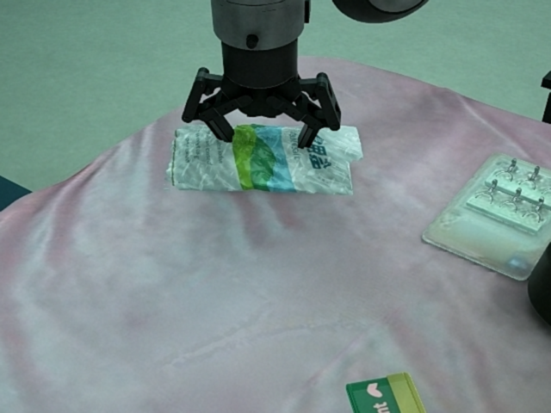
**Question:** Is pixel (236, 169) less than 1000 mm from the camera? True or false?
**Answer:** true

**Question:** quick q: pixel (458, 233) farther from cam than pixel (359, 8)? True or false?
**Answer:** true

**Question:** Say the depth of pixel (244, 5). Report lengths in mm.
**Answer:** Approximately 615 mm.

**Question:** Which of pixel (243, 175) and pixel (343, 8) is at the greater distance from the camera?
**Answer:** My answer is pixel (243, 175).

